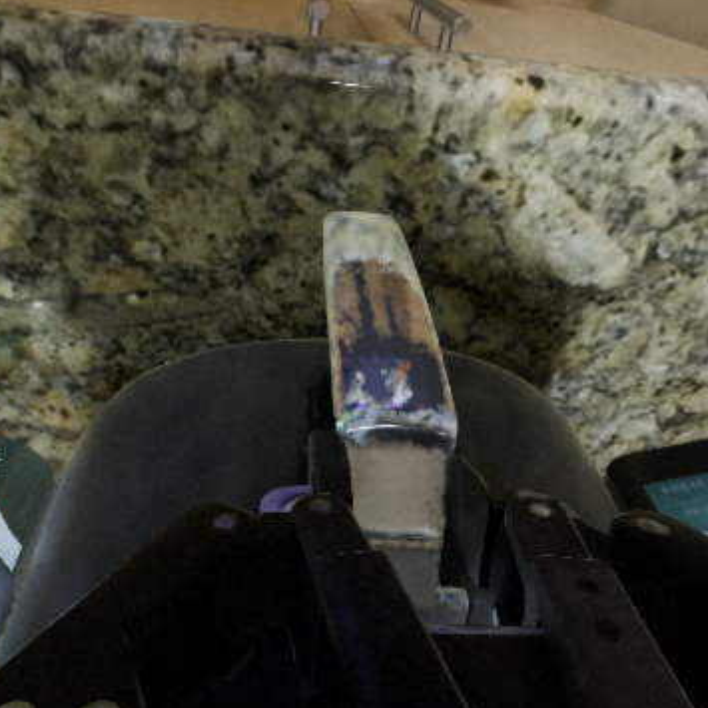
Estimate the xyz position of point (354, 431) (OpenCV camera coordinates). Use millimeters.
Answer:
(0, 19, 157)

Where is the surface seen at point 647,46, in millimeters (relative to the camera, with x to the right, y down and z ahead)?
(305, -323, 669)

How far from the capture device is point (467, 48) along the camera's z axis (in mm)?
511

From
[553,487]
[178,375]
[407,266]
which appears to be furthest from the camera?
[178,375]

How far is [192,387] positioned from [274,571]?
152 millimetres

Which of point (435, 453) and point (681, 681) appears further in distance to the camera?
point (435, 453)

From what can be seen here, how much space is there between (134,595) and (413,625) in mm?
41

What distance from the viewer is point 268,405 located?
0.794ft

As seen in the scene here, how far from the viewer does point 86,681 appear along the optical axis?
78 mm

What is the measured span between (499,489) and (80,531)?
0.151 m

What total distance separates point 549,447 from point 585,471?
0.069 ft

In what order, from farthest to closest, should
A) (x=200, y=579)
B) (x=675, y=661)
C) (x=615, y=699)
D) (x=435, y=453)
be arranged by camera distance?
(x=435, y=453) → (x=675, y=661) → (x=200, y=579) → (x=615, y=699)

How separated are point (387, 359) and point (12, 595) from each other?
25.7 cm

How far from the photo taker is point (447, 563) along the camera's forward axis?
20.0cm

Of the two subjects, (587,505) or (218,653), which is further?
(587,505)

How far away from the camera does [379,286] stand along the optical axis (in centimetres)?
19.6

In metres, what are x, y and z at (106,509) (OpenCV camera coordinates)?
(-0.086, 0.054, 0.217)

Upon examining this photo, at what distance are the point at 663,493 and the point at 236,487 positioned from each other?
254 millimetres

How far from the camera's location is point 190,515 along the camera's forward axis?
116mm

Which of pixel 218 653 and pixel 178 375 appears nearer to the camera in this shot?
pixel 218 653

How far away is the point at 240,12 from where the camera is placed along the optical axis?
1.708 feet

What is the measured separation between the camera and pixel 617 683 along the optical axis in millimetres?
81

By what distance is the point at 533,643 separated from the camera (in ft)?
0.318
